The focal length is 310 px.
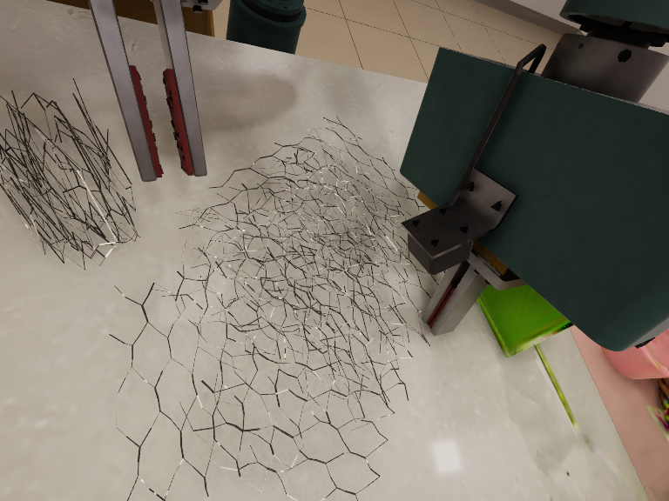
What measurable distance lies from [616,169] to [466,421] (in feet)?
0.565

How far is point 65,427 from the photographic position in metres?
0.135

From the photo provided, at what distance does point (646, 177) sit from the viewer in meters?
0.099

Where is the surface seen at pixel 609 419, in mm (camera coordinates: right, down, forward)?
(221, 136, 252)

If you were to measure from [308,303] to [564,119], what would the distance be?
0.155m

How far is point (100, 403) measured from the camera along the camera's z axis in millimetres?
143

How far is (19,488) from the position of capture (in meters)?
0.123

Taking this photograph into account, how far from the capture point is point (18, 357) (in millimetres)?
139

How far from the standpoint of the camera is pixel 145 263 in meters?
0.174

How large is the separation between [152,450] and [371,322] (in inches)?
5.27

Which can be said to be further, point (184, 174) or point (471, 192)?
point (184, 174)

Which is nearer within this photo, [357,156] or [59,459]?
[59,459]

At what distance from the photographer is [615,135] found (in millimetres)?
105

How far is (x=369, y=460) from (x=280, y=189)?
0.180 meters

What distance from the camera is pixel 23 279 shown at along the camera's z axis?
5.95 inches

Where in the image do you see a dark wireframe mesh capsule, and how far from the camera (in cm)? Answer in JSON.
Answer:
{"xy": [23, 164], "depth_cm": 16.0}

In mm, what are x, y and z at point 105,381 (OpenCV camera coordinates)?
(-107, 61, 147)

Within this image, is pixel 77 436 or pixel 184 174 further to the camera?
pixel 184 174
